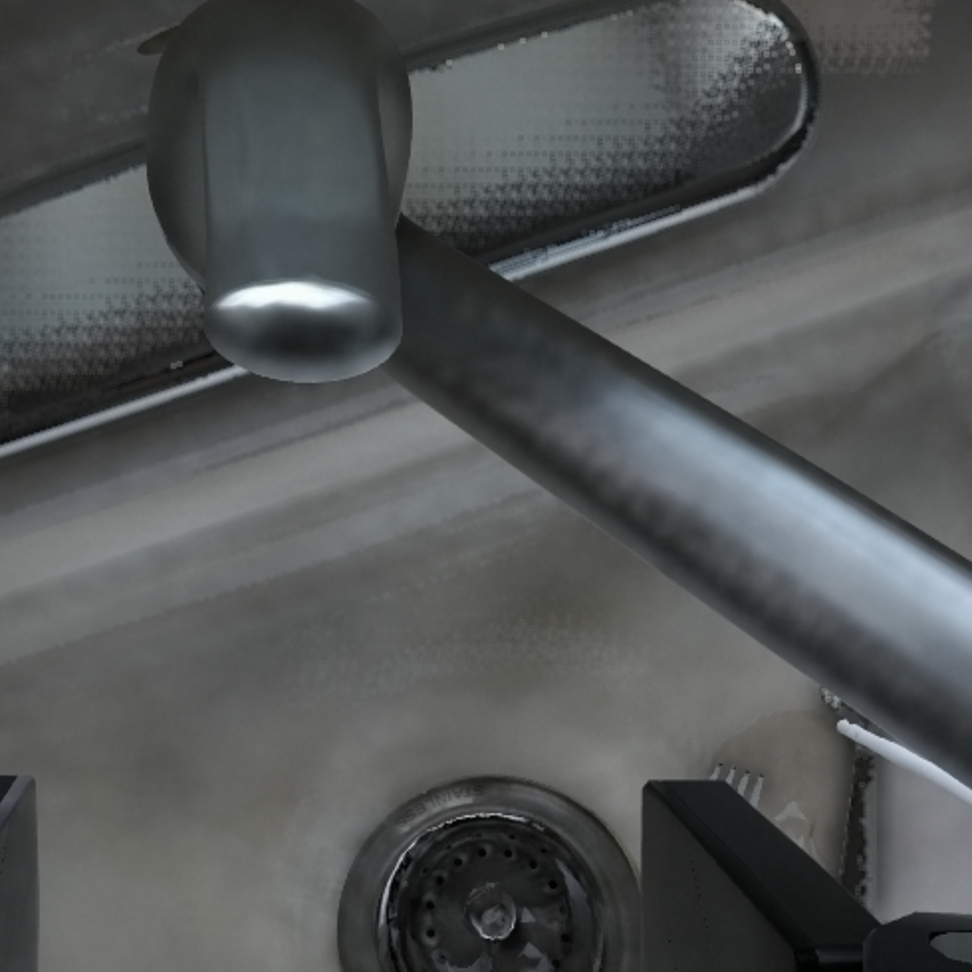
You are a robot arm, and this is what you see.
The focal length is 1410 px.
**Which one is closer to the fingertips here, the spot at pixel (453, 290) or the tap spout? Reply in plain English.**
If you compare the spot at pixel (453, 290) and the tap spout, the one nearest the gripper jaws is the tap spout.

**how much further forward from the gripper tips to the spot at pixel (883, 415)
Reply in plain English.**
For the fingertips to be even with the spot at pixel (883, 415), the arm must advance 39.0 cm.

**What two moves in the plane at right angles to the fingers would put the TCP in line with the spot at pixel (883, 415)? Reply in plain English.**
Centering the claw on the spot at pixel (883, 415) means moving it 21.1 cm to the right and 2.7 cm up.

